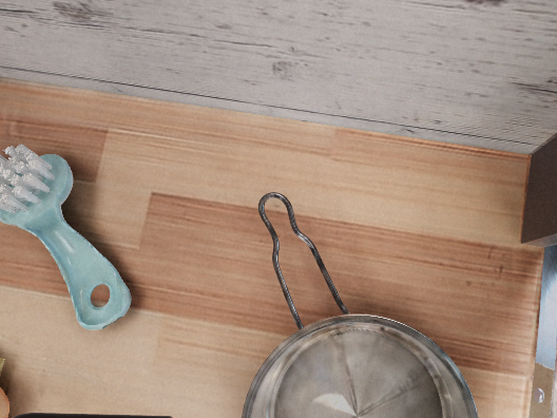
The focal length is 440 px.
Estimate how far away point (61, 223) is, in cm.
21.1
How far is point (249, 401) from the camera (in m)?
0.179
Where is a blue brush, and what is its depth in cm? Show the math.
Pixel: (27, 182)
Edge pixels: (6, 158), (127, 311)
Span in the image = √((127 - 6)² + (311 - 158)²) = 195 px
Real span ≈ 9.2 cm
Depth = focal length × real span / span in the image = 440 × 9.2 / 195 = 20.8 cm
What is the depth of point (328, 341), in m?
0.209
